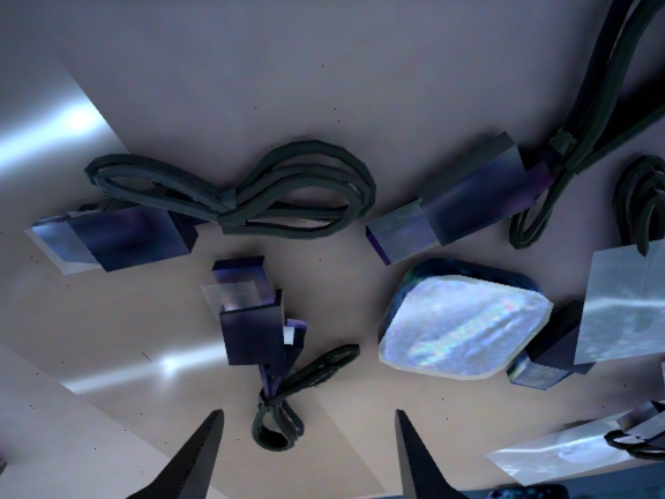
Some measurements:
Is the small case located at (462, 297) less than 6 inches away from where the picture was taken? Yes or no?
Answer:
yes
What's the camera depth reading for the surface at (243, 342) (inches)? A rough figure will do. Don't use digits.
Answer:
four inches
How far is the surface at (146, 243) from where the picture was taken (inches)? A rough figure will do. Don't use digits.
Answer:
three inches
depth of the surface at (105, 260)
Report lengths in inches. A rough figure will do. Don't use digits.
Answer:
four inches
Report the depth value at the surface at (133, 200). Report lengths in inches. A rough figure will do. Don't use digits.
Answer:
three inches
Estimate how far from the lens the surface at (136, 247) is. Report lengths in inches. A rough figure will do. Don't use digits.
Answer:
three inches
